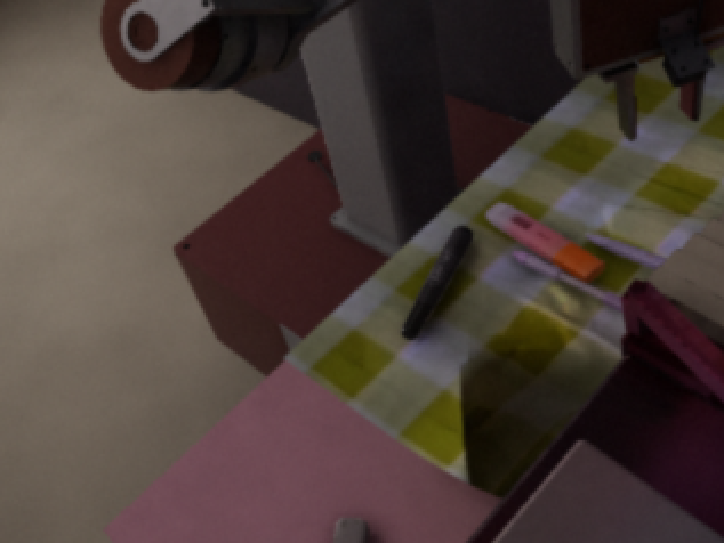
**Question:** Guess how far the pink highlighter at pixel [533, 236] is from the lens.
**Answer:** about 2.5 feet

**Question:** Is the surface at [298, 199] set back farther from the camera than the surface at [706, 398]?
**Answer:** yes

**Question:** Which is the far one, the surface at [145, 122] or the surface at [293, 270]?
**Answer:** the surface at [145, 122]

